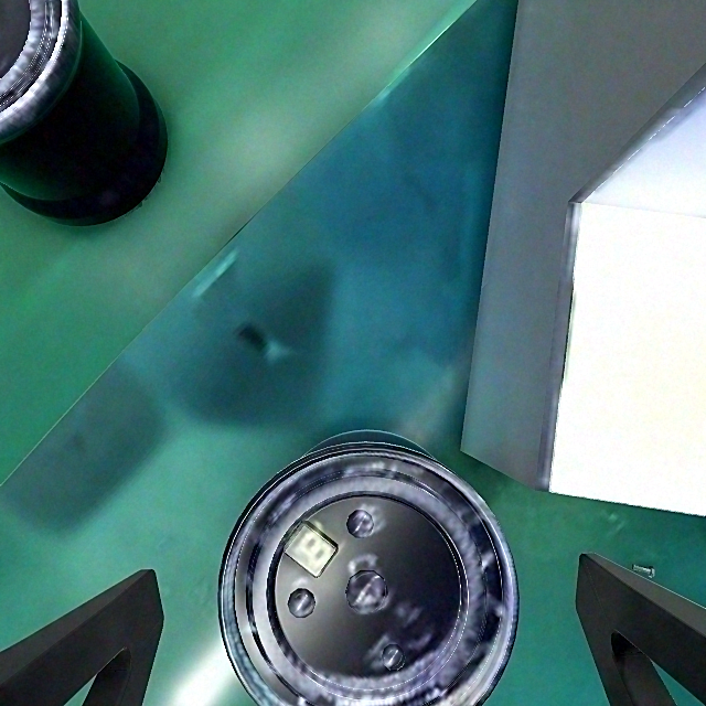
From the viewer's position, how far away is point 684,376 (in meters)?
0.107

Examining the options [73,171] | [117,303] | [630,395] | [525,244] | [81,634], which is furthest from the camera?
[117,303]

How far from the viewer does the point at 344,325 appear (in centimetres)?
19.9

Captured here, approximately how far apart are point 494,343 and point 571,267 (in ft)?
0.177

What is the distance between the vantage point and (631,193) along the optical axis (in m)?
0.104

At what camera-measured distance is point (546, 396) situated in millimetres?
108

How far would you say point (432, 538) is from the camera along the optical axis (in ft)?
0.406

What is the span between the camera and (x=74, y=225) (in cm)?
20.7

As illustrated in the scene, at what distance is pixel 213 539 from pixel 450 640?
10.5 cm

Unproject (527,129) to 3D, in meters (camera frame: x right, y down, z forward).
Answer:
(0.055, -0.071, 0.159)

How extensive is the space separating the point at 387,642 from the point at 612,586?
0.187 feet

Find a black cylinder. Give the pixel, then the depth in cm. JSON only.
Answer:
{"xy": [366, 608], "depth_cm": 12.1}

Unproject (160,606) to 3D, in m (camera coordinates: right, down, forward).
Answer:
(-0.041, 0.054, 0.107)

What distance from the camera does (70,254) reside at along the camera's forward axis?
20.9cm

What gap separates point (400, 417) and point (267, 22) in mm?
177

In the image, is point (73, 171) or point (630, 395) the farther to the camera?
point (73, 171)

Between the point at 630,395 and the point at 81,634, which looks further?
the point at 630,395

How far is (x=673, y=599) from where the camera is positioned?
7.9 cm
